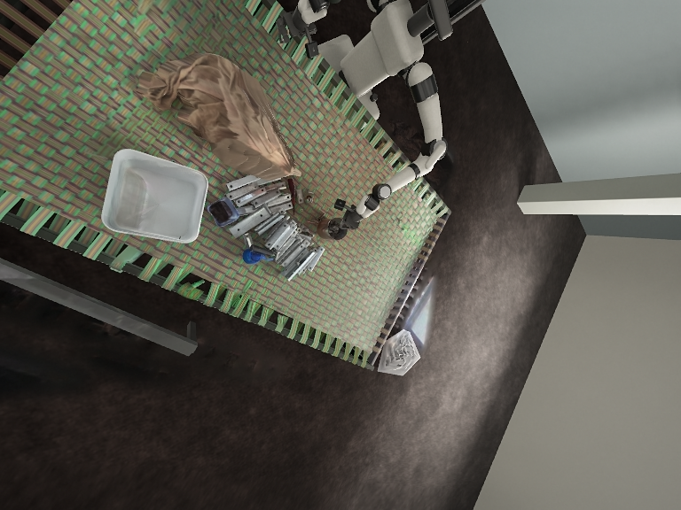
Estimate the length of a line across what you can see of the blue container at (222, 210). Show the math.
Physical span ~ 10.1 cm
Endpoints: (217, 201), (229, 223)
Span in pixels = sqrt((229 - 217)**2 + (223 - 201)**2) = 25 px
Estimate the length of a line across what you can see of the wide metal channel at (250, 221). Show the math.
Physical span ~ 19.5 cm
Endpoints: (232, 233), (269, 209)
Span in pixels = sqrt((269 - 232)**2 + (233 - 209)**2) = 44 px
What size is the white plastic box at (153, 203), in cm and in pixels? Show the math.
Physical span ~ 24.6 cm
Endpoints: (147, 237), (163, 159)
Span in pixels = sqrt((163 - 147)**2 + (237 - 159)**2) = 80 px
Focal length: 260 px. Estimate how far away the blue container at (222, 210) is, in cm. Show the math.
Distance = focal length * physical span / span in pixels = 260 * 10.1 / 25 = 105.0 cm
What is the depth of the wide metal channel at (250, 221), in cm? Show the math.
Distance = focal length * physical span / span in pixels = 260 * 19.5 / 44 = 115.2 cm
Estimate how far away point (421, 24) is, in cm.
87.6
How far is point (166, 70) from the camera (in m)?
0.884
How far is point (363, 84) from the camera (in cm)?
119.4
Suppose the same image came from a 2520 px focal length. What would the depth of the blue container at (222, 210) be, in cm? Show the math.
Distance = focal length * physical span / span in pixels = 2520 * 10.1 / 25 = 1018.1 cm
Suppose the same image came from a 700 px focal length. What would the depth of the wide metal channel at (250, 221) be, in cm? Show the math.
Distance = focal length * physical span / span in pixels = 700 * 19.5 / 44 = 310.2 cm
